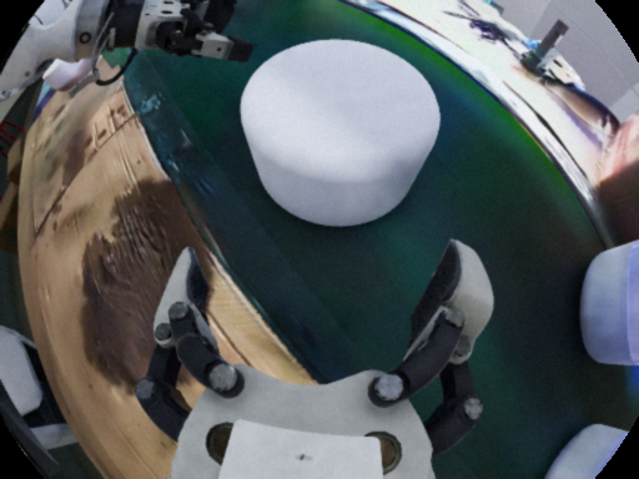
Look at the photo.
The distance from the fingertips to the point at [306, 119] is 7.6 centimeters.
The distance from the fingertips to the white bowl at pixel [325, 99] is 9.5 centimeters.
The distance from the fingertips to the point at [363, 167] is 5.0 centimeters.
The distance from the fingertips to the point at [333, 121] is 7.5 centimeters.
